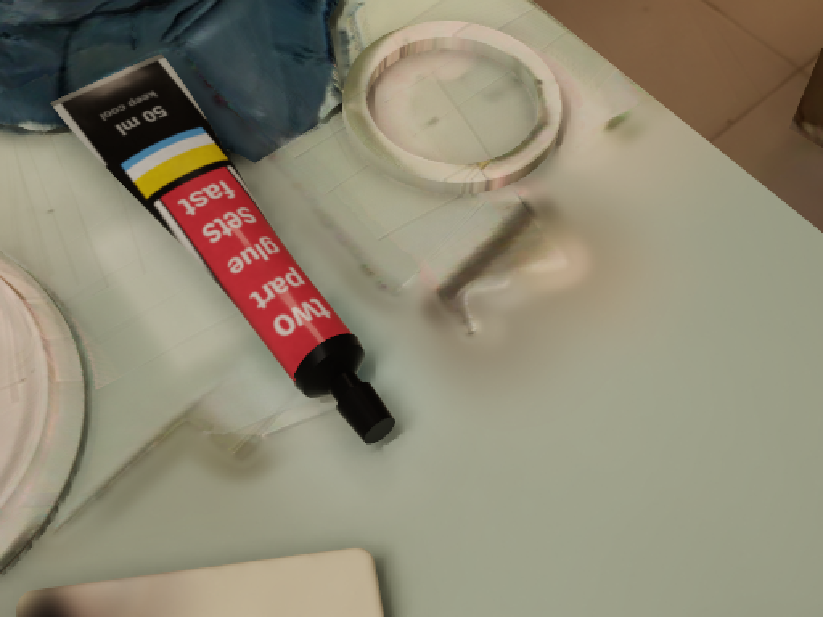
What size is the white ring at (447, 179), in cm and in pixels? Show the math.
True size ≈ 9.5 cm
Opposite edges: (342, 107), (562, 107)
Apparent size = 562 - 342 = 220 px
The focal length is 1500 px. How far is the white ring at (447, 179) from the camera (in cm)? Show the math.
Distance from the camera = focal length · true size / apparent size = 1500 · 9.5 / 220 = 64.8 cm
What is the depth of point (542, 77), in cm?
65.6
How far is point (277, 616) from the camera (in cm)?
49.6
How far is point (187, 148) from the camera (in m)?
0.602
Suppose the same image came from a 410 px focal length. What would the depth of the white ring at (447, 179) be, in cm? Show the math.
Distance from the camera = focal length · true size / apparent size = 410 · 9.5 / 220 = 17.7 cm
